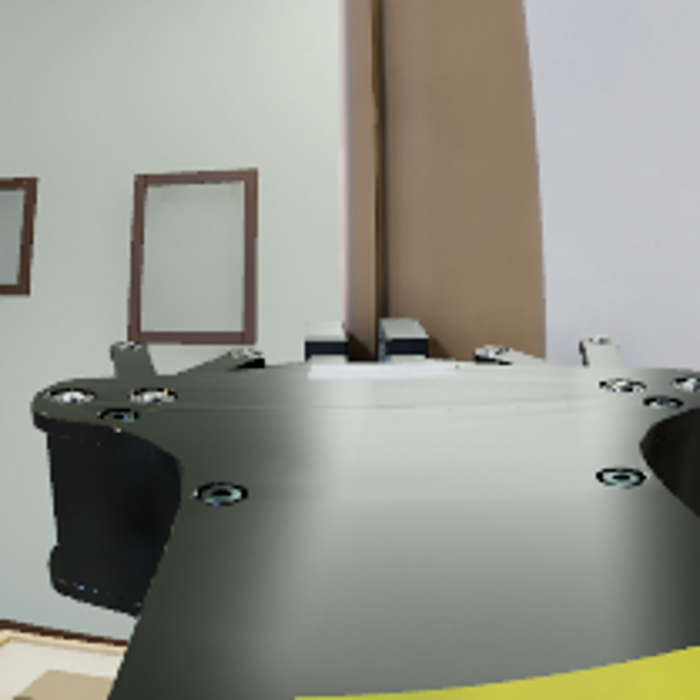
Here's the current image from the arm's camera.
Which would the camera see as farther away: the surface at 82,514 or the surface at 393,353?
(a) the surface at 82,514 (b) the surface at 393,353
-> b
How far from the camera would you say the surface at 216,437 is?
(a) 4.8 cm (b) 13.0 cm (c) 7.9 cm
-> c
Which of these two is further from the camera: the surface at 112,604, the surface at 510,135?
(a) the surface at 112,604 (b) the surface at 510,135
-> b
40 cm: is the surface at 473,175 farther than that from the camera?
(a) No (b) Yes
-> a
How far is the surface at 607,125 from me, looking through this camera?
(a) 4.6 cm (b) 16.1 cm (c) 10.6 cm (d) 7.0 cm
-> b
